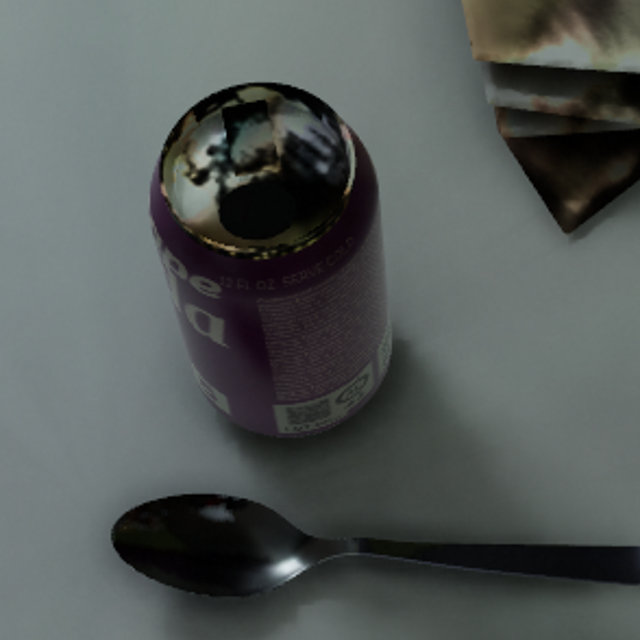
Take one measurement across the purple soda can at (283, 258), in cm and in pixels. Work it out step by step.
Real size ~ 6.3 cm
Edge pixels: (163, 269), (382, 250)
Apparent size = sqrt((382 - 163)**2 + (269 - 250)**2) = 220 px
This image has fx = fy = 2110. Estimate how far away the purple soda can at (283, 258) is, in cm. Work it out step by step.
Depth = focal length * real size / apparent size = 2110 * 6.3 / 220 = 60.4 cm
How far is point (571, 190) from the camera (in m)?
0.706
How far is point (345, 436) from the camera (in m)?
0.675
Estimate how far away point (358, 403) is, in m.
0.664
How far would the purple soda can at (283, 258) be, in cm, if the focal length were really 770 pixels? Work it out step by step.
Depth = focal length * real size / apparent size = 770 * 6.3 / 220 = 22.1 cm
